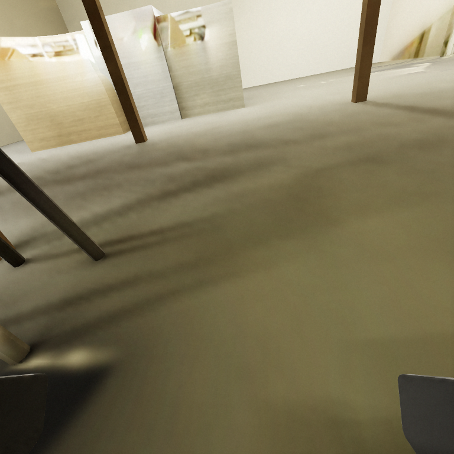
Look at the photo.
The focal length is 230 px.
After a 400 millimeters push forward along its pointing axis, is the end effector still shy of the surface at [297, 309]?
no
Does the surface at [297, 309] lie on the left-hand or right-hand side of the gripper?
right
need to line the fingers up with the surface at [125, 339], which way, left or right?
left
distance from fingertips to the surface at [66, 330]?
333 millimeters
What's the remaining forward stroke to the surface at [125, 339]?
227 millimeters
